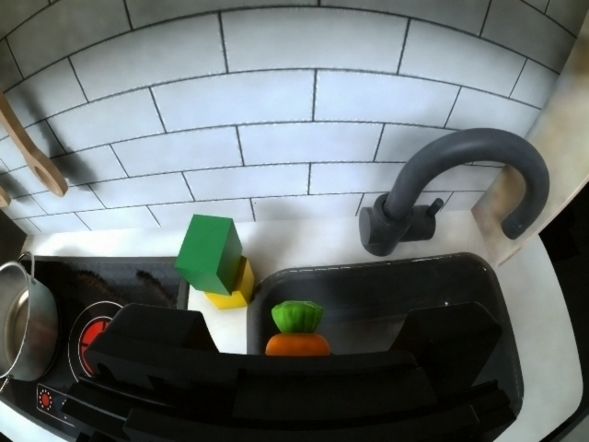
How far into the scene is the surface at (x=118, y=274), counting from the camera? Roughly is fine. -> It's roughly 21 centimeters from the lens.
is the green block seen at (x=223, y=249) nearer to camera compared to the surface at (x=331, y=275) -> Yes
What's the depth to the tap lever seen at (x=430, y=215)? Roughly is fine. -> I'd estimate 20 centimeters.
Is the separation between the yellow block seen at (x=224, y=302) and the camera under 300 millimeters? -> Yes
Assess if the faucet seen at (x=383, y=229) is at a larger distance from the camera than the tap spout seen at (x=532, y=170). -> Yes
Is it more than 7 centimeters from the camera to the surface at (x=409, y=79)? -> Yes
